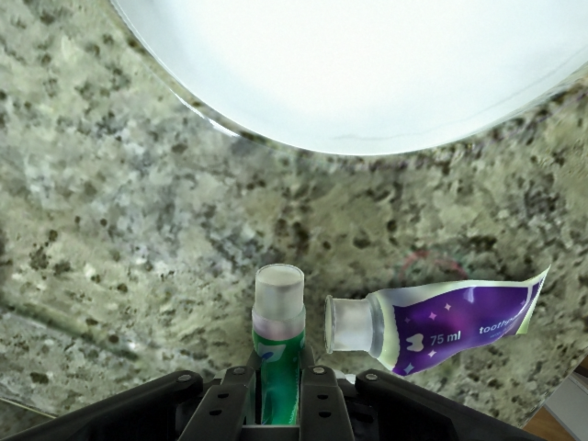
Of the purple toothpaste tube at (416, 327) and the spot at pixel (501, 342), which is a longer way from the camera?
spot at pixel (501, 342)
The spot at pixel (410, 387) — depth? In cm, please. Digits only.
9.7
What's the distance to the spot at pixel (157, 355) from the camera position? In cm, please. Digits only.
19.3
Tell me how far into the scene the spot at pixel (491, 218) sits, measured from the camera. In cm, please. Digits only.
17.3
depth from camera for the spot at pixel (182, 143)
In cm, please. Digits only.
16.0
